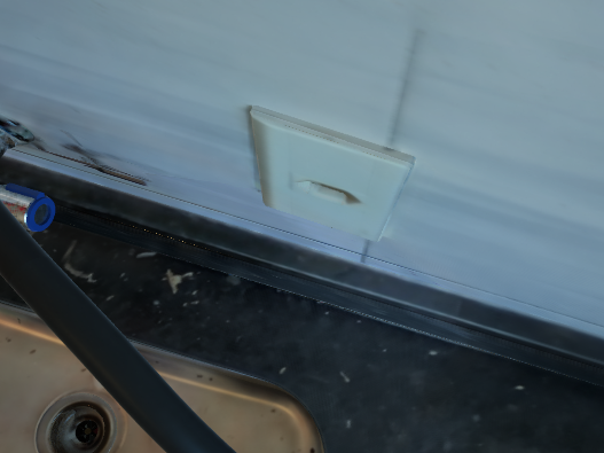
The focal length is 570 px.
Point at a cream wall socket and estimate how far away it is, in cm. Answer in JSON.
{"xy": [357, 182], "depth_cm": 30.4}
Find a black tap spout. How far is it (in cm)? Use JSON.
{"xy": [55, 290], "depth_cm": 25.1}
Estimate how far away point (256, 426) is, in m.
0.679
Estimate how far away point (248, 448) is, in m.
0.670
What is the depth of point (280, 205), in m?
0.370
